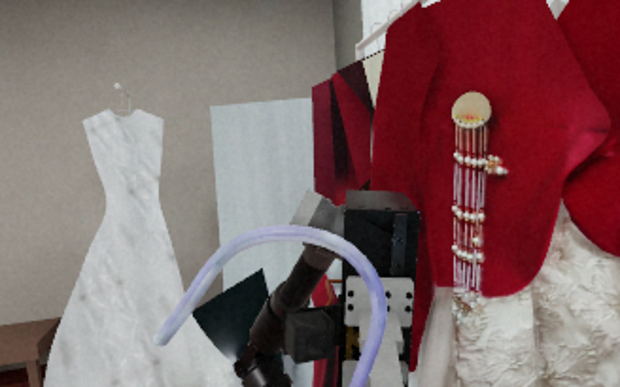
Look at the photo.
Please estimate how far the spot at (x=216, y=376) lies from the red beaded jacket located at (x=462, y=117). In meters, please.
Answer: 1.694
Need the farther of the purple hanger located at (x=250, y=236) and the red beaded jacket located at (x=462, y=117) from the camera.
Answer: red beaded jacket
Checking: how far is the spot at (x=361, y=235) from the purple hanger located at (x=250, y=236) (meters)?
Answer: 0.146
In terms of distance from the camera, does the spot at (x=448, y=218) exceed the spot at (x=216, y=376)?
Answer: no
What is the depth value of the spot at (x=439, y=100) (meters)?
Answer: 0.618
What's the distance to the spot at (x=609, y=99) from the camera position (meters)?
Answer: 0.548
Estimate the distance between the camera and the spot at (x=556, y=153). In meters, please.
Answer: 0.547
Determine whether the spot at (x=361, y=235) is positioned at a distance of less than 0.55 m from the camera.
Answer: yes
